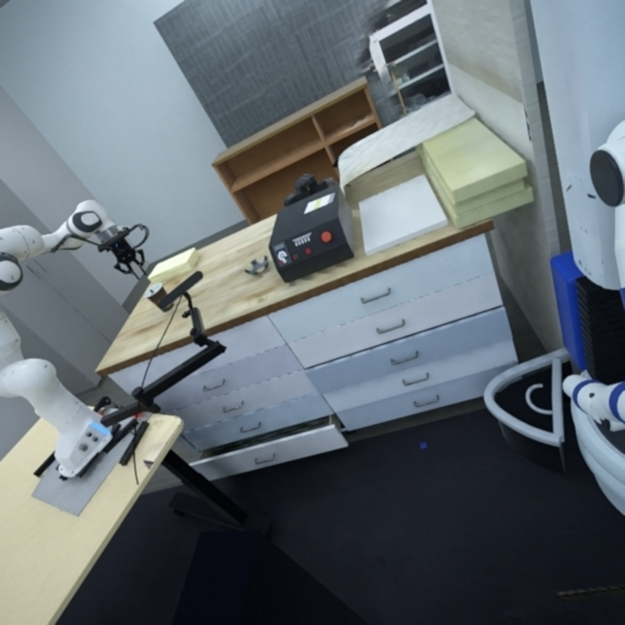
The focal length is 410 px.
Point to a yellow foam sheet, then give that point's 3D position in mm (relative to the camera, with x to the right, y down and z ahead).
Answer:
(477, 163), at (482, -435, 1201)

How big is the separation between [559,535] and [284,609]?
954 millimetres

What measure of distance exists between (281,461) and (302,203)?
115.1cm

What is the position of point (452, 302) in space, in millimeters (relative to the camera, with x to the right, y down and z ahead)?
(476, -35, 1398)

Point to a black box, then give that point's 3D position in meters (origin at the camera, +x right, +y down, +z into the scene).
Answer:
(328, 218), at (0.053, -0.314, 1.370)

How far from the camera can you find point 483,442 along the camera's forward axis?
1655mm

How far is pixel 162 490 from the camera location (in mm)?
2284

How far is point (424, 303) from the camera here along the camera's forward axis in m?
1.406

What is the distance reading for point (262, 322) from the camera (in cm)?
148.5

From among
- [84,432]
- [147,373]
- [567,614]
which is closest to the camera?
[567,614]

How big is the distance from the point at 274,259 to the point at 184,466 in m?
0.861

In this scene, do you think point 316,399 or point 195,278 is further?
point 316,399

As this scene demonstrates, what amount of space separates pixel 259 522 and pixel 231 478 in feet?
1.339

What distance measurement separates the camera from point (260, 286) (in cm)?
156.3

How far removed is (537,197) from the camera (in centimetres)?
117.2

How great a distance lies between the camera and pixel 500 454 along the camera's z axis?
62.53 inches

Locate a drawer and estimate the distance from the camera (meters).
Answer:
(203, 438), 1.919 meters

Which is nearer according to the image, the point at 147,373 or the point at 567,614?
the point at 567,614

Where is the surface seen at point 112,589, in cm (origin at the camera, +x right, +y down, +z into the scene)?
(-94.6, 131.3, 194.3)

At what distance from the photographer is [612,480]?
1149 millimetres
